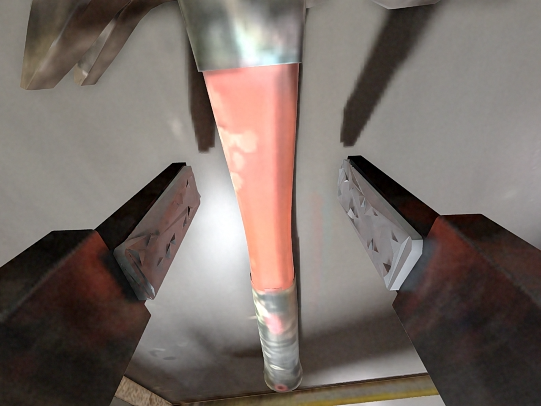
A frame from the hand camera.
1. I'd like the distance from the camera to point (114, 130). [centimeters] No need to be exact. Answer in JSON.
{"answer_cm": 8}
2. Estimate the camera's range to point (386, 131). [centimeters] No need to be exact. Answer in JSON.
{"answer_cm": 8}
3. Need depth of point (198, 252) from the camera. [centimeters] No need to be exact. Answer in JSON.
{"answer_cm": 12}
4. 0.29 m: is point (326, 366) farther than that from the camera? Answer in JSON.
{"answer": false}
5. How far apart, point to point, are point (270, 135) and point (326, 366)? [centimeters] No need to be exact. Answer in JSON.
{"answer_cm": 24}
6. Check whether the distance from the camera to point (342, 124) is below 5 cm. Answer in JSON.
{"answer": false}
